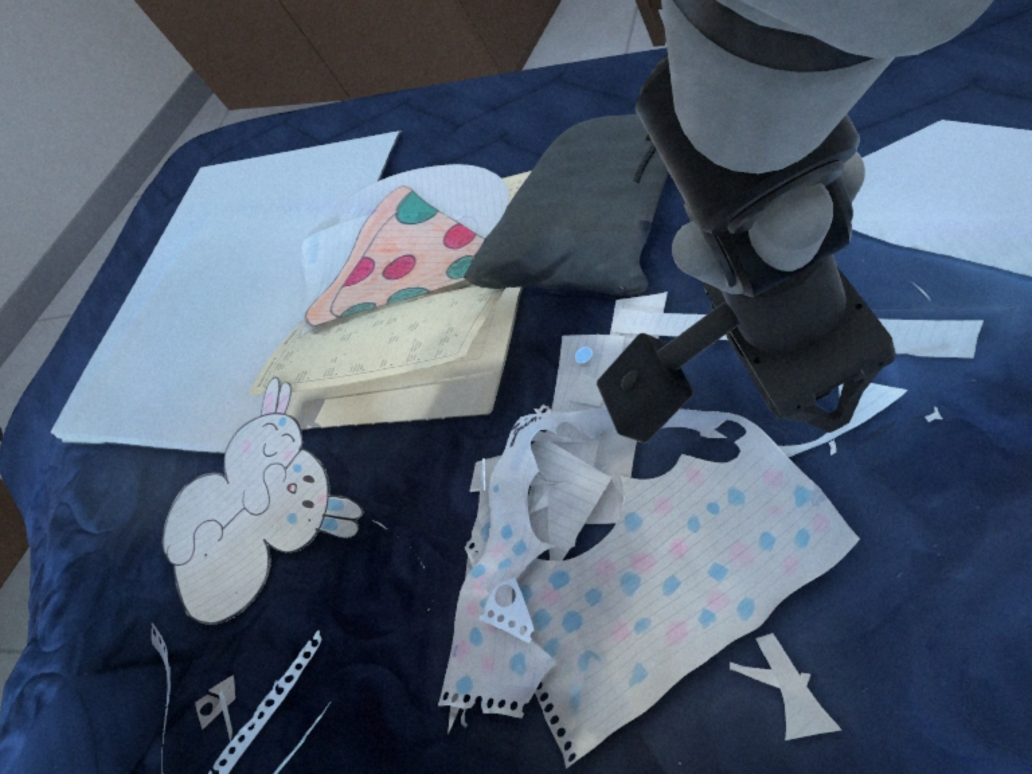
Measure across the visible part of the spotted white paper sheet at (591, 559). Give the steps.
Physical span ~ 25.4 cm
Edge pixels: (444, 679), (757, 426)
Span in pixels = sqrt((757 - 444)**2 + (679 - 426)**2) = 402 px
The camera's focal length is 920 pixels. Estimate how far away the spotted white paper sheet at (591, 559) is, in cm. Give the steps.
Distance from the camera = focal length * physical span / span in pixels = 920 * 25.4 / 402 = 58.1 cm
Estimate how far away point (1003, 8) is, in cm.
74.4
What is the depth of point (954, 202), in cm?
64.5
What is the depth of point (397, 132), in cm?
96.6
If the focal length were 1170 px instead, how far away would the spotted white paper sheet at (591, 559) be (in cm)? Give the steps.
Distance from the camera = focal length * physical span / span in pixels = 1170 * 25.4 / 402 = 73.9 cm
